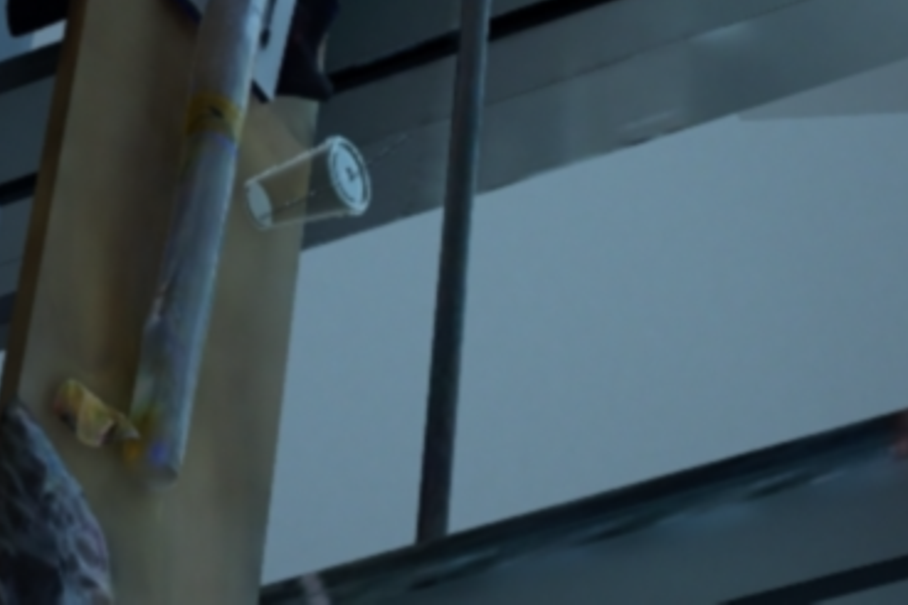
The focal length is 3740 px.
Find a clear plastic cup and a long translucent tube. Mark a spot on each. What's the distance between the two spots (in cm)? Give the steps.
Clear plastic cup: at (267, 208), depth ≈ 432.3 cm
Long translucent tube: at (159, 423), depth ≈ 393.8 cm
Gap across the image ≈ 24.2 cm
Depth gap = 432.3 - 393.8 = 38.5 cm
Distance = √(gap across the image² + depth gap²) = √(24.2² + 38.5²) = 45.5 cm
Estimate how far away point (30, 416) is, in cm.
379.3
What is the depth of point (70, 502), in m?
3.798
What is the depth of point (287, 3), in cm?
453.4
